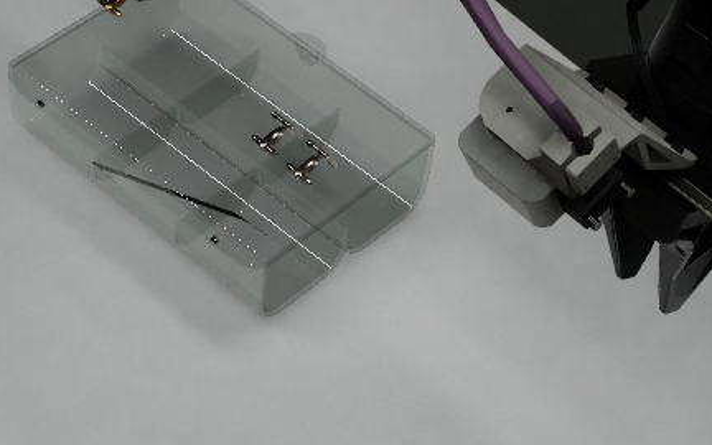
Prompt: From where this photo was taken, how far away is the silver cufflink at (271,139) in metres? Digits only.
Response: 1.014

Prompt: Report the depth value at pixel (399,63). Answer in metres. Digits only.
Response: 1.143

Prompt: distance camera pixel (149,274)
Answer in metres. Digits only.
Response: 1.027

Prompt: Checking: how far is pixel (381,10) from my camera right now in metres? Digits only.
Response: 1.170

